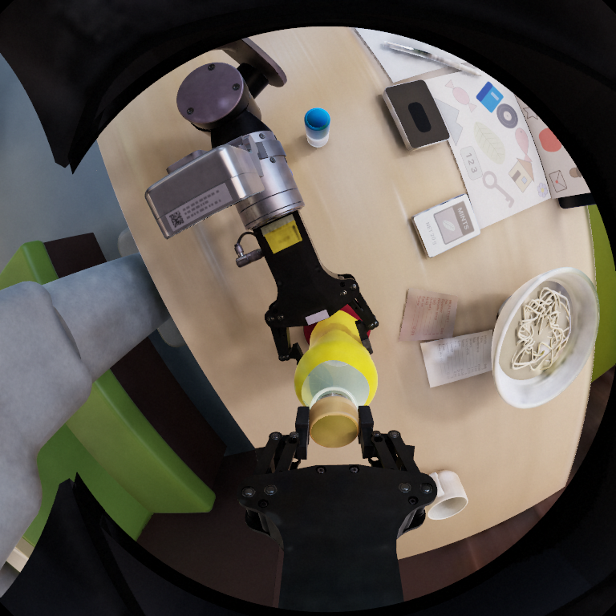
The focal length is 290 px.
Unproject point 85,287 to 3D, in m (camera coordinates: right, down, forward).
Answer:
(-0.321, -0.029, 0.338)

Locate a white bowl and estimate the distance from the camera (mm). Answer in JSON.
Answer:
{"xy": [528, 366], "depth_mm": 343}

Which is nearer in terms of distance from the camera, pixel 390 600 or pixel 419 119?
pixel 390 600

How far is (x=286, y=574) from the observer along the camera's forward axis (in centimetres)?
7.3

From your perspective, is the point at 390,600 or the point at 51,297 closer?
the point at 390,600

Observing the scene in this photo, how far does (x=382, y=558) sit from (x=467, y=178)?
40.5cm

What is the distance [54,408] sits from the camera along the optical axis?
22.6 cm

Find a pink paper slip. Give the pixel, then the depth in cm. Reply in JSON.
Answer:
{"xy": [427, 321], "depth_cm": 39.0}

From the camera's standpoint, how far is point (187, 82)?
17.5 cm

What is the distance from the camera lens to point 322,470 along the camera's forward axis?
124 mm

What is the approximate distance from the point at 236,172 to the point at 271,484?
0.429 ft

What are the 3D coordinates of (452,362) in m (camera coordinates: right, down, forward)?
(0.223, 0.083, 0.410)

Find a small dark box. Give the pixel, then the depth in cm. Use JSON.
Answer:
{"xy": [419, 123], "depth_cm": 29.2}

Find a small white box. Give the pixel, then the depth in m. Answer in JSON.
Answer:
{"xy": [455, 222], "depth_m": 0.337}

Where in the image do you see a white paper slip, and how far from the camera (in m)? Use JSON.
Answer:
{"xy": [455, 361], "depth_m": 0.409}

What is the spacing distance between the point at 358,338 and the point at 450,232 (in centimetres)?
19.2

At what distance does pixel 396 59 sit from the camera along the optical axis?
27.6 centimetres

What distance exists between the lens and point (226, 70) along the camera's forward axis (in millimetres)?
172

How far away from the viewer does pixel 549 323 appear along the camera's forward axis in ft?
1.04

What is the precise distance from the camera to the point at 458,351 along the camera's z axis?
403 millimetres

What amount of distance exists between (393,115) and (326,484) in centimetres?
38.0

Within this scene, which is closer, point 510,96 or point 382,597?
point 382,597
